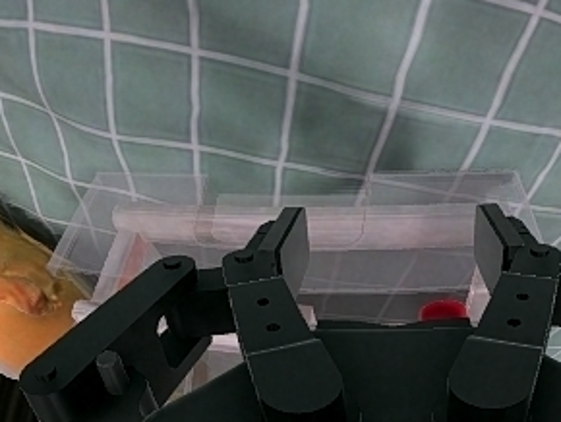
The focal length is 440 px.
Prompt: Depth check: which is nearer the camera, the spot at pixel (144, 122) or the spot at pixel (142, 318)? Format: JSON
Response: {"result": "spot at pixel (142, 318)"}

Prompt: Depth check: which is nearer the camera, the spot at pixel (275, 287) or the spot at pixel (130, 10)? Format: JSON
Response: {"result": "spot at pixel (275, 287)"}

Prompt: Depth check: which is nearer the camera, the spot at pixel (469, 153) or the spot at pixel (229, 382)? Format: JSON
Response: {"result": "spot at pixel (229, 382)"}

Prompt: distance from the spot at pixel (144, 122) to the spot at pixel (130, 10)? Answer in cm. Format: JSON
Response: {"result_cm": 5.0}

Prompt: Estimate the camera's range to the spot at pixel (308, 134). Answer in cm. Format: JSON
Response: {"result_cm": 17.4}

